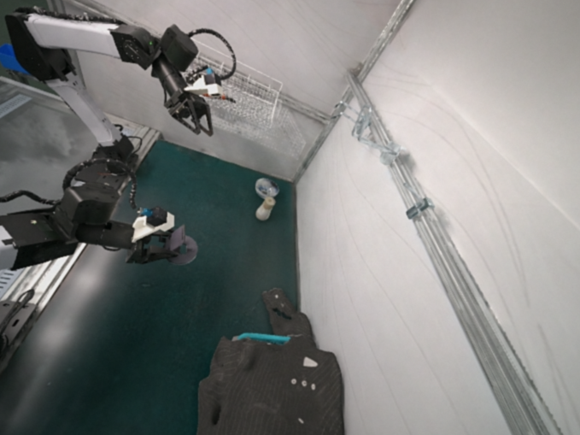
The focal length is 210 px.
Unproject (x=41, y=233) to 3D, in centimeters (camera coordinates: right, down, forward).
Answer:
(-40.4, 2.7, 32.4)

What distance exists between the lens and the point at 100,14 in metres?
0.676

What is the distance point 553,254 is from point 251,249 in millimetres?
766

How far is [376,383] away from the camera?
46.2 centimetres

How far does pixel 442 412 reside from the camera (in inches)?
13.59

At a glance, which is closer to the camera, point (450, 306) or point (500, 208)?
point (500, 208)

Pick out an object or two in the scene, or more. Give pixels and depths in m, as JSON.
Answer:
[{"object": "dark grey shirt", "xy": [257, 408], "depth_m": 0.474}, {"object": "turquoise basket", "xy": [260, 338], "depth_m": 0.592}]

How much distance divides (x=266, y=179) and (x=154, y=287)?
66.9 centimetres

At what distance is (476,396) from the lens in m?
0.315

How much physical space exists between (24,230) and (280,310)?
2.191 feet

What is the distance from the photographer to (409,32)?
0.676 metres

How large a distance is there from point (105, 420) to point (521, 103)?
1.007m

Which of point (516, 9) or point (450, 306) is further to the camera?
point (516, 9)

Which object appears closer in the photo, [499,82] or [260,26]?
[499,82]

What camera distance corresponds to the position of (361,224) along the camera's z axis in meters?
0.642

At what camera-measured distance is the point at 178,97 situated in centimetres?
52.0

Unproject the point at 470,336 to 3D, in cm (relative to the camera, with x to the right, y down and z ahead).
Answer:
(23.1, 15.5, 28.8)

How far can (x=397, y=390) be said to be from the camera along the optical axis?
16.40 inches
